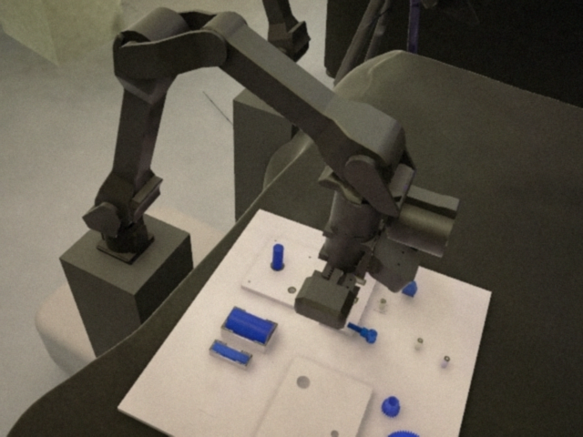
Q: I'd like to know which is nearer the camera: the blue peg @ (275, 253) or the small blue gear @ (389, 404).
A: The small blue gear
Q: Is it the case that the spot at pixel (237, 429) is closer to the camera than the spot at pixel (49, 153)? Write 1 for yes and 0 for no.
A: 1
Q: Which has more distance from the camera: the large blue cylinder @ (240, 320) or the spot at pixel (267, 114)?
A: The spot at pixel (267, 114)
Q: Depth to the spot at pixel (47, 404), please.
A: 66.8cm
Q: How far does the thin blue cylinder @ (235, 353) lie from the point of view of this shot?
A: 70.5cm
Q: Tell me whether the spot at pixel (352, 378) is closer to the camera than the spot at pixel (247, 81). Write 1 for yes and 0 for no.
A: 0
